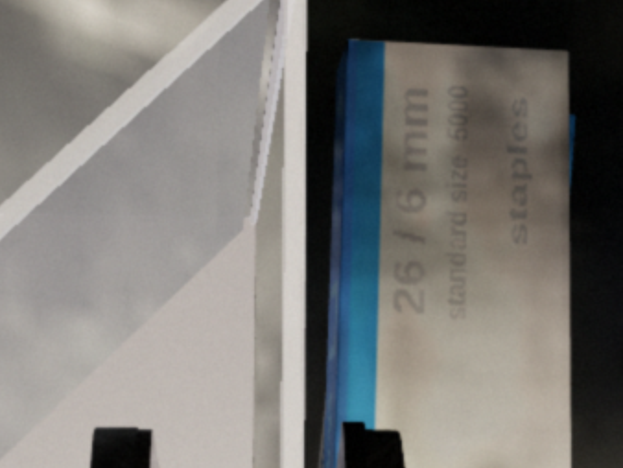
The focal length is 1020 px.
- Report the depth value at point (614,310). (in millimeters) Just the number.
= 285
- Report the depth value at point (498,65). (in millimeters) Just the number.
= 252
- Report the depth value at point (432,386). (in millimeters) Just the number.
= 234
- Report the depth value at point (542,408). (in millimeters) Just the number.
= 235
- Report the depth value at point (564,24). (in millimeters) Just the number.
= 303
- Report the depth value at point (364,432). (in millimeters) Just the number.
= 120
